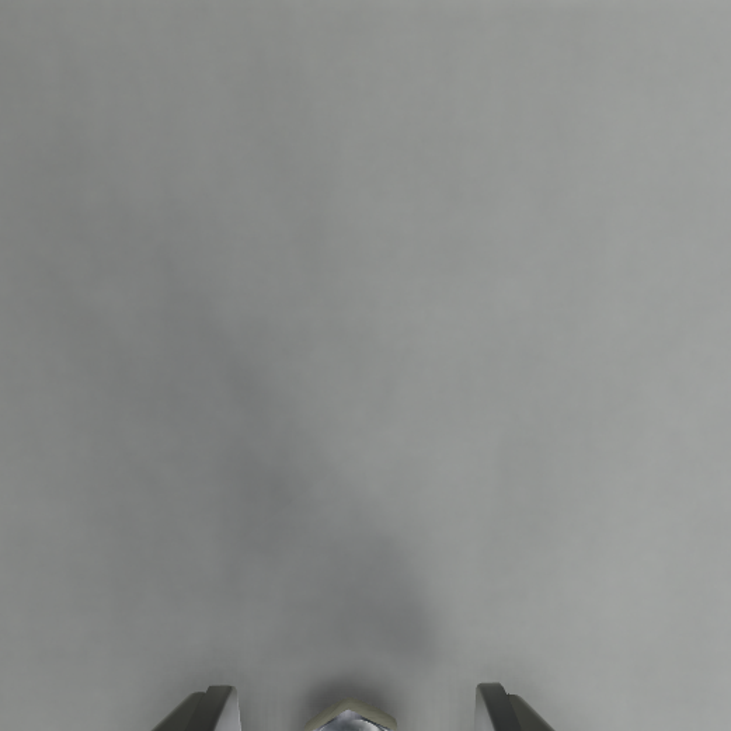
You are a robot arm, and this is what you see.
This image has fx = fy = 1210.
The point at x=167, y=657 is located 3.6cm from the end effector's fingertips.
Centering the tool tip on the point at x=244, y=132 calls for a sideways translation of 1.3cm to the left.
Ignoring sideways offset, the point at x=244, y=132 is ahead of the fingertips along the approach axis by 5.3cm.
